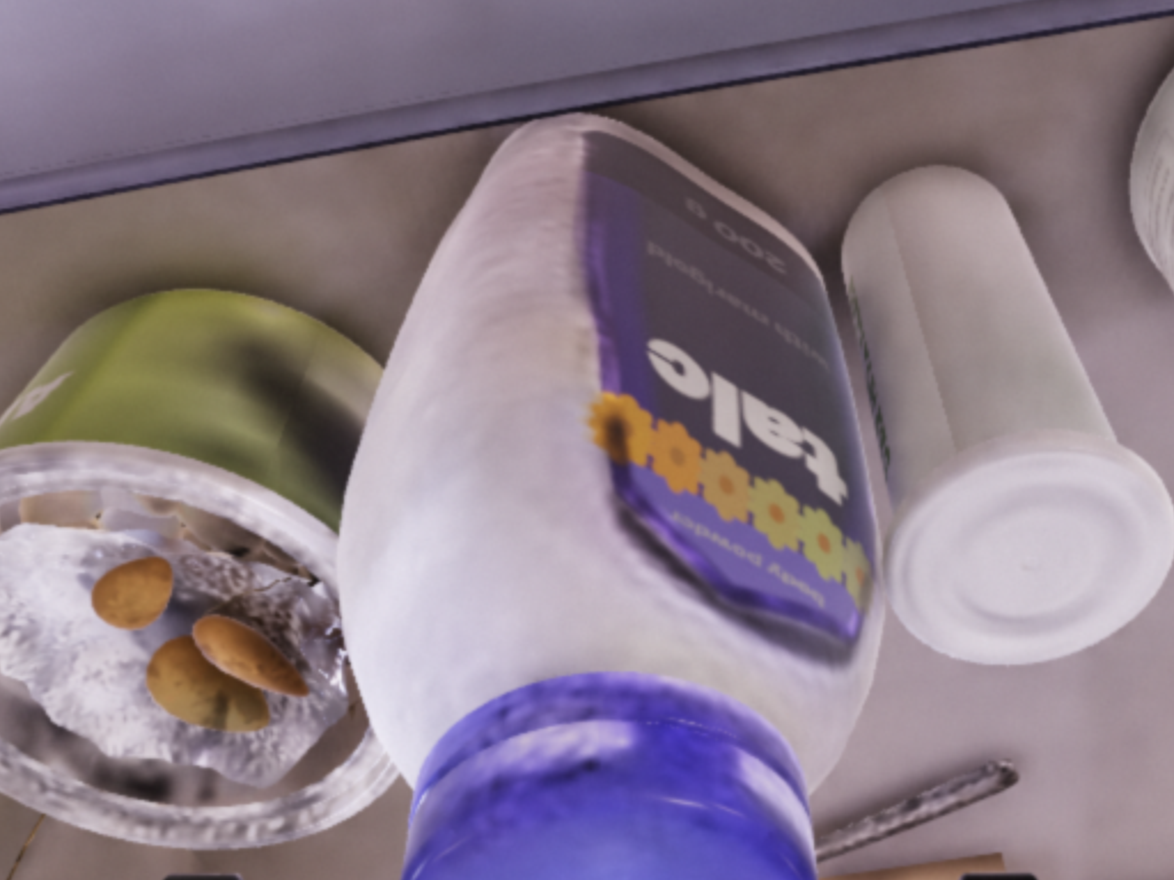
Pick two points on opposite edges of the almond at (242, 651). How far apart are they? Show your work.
Actual size ≈ 2.1 cm
Edges: (193, 626), (306, 683)
Apparent size = √((306 − 193)² + (683 − 626)²) = 127 px
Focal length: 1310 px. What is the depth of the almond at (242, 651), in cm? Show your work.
Distance = focal length × actual size / apparent size = 1310 × 2.1 / 127 = 21.7 cm
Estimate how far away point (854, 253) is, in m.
0.212
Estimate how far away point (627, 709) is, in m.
0.121
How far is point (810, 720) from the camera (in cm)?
14.0
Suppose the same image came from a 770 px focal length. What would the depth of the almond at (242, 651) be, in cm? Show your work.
Distance = focal length × actual size / apparent size = 770 × 2.1 / 127 = 12.7 cm
